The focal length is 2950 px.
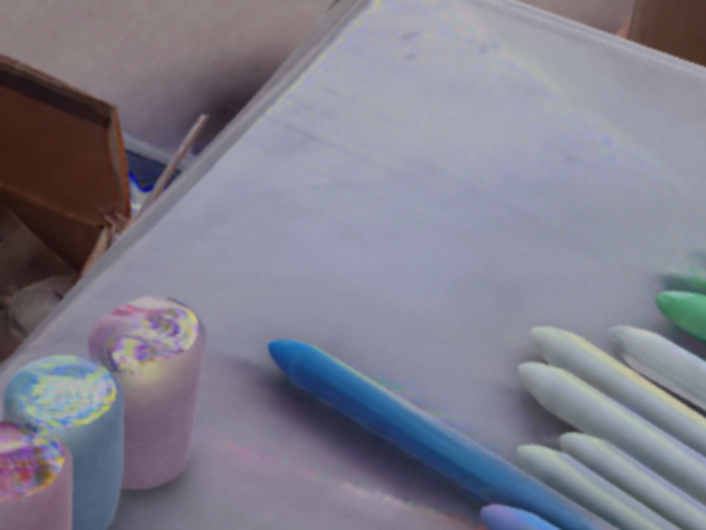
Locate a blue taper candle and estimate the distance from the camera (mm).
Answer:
(357, 402), 1410 mm

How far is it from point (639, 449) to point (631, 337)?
0.075 m

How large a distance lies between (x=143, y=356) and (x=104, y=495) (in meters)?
0.066

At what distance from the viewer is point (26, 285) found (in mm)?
1739

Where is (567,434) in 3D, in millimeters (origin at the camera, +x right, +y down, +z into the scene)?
(103, 82, 1416)

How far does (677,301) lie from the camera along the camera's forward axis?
1487 mm

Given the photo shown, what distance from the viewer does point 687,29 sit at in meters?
2.212

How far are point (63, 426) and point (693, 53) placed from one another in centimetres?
104.1

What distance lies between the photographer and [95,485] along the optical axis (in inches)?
51.76

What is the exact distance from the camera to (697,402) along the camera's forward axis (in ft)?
4.769

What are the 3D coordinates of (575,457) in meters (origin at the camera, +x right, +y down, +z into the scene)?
(0.107, 0.092, 1.408)

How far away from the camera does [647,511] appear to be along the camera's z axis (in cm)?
137.9

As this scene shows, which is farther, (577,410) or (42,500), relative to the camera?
(577,410)

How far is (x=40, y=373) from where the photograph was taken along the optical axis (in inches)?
51.47

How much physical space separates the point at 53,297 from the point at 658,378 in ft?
1.313

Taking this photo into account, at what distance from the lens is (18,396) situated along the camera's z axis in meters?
1.295
